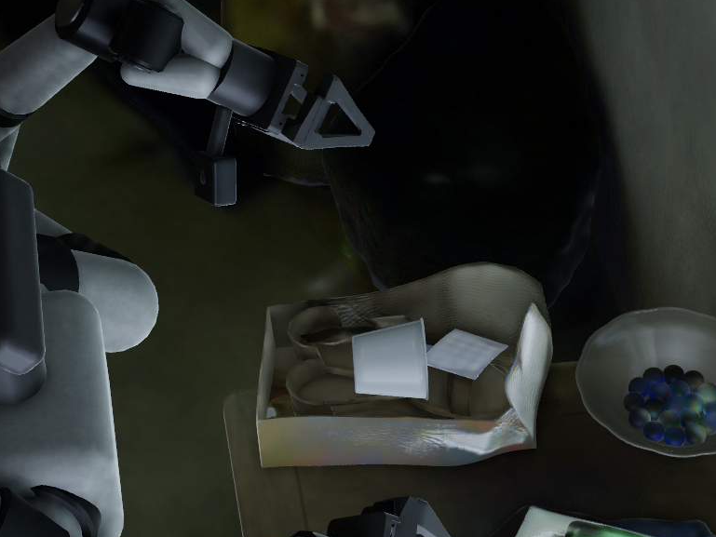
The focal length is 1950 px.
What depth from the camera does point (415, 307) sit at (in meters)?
2.149

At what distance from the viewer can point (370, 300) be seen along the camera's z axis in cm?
214.1

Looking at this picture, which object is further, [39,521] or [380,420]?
[380,420]

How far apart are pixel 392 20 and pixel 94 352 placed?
1338 mm

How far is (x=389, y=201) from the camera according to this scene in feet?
8.561

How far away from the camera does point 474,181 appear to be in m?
2.640

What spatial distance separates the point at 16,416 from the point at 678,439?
2.690ft

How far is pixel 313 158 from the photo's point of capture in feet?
9.440

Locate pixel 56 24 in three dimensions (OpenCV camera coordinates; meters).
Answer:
(-0.262, -0.212, 1.693)

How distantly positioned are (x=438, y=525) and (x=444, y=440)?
0.635m

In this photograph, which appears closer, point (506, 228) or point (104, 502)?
point (104, 502)

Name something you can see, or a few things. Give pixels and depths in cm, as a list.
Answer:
- translucent white plastic cup [387,374]: 201.7 cm

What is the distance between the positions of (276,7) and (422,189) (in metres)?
0.395

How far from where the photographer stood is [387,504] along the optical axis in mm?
1381

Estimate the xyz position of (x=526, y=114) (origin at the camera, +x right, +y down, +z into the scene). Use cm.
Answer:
(22.9, -21.0, 265.4)

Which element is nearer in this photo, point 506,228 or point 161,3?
point 161,3

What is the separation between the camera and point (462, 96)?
267.8cm

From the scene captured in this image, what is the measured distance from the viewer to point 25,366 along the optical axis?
4.473ft
